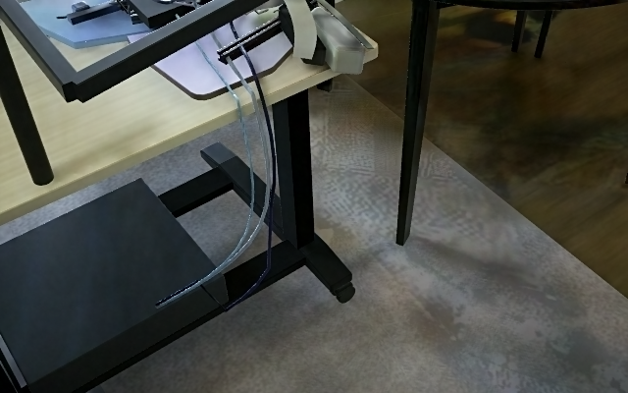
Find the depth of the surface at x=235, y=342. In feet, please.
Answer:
6.0 feet
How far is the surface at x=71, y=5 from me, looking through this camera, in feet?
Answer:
4.8 feet
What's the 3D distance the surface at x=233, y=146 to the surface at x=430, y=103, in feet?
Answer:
2.1 feet
